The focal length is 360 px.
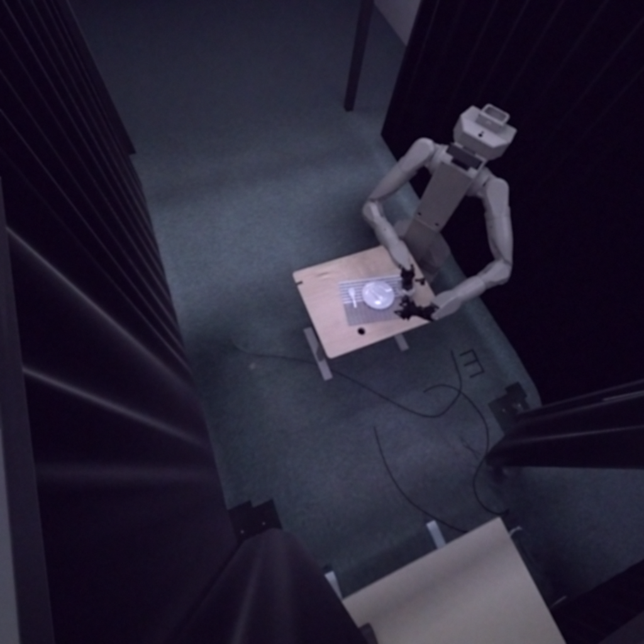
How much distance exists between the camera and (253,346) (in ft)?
8.76

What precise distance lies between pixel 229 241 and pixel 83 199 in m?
1.85

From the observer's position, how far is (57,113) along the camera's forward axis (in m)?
1.25

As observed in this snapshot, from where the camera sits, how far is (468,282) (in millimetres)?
1869

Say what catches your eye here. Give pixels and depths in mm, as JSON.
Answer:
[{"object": "white plate", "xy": [383, 287], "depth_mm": 2250}, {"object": "striped placemat", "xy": [357, 317], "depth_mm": 2160}]

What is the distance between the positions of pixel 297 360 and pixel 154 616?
1955 millimetres

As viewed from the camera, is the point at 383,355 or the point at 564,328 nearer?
the point at 564,328

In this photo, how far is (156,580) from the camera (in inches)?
31.63

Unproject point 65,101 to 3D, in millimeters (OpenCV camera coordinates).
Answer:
(-1007, -866, 1398)

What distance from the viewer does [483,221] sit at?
250.9cm

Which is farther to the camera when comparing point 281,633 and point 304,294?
point 304,294

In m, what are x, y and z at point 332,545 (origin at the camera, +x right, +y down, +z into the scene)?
(0.065, 1.396, 2.220)

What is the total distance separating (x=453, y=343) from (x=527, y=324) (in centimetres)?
56.9

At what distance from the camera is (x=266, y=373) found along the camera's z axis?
2602mm

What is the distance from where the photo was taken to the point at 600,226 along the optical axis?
179.5 centimetres

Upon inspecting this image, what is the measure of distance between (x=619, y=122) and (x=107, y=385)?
7.453 feet

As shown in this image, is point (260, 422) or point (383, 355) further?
point (383, 355)

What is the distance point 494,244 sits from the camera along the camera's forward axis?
190.1 cm
